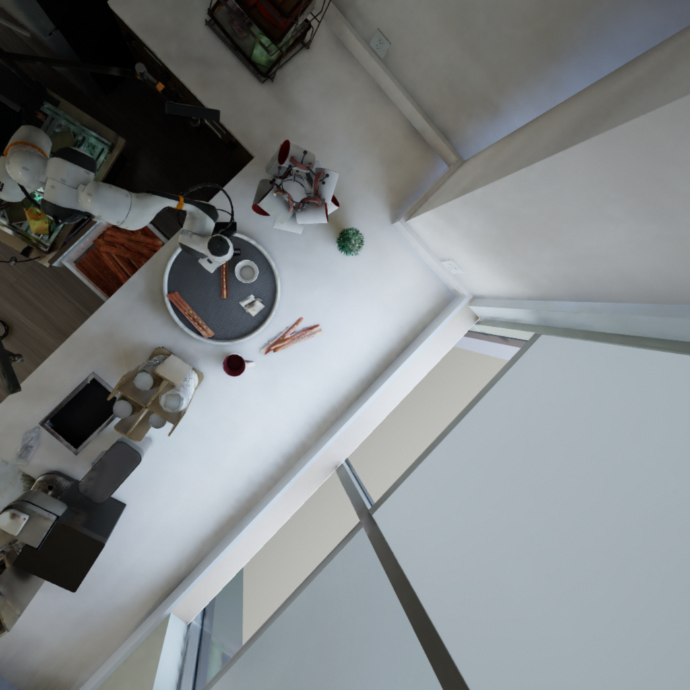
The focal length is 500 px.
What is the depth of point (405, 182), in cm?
212.8
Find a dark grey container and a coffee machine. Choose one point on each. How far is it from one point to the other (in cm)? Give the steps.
Dark grey container: at (128, 457), depth ≈ 181.5 cm
Coffee machine: at (72, 521), depth ≈ 173.3 cm
Difference across the image ≈ 25.5 cm
Depth difference = 181.5 - 173.3 = 8.2 cm
Distance = sqrt(difference across the image^2 + depth difference^2) = sqrt(25.5^2 + 8.2^2) = 26.8 cm
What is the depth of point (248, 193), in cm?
201.0
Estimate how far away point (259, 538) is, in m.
2.054
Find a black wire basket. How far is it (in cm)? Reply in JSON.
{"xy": [249, 44], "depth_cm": 194.4}
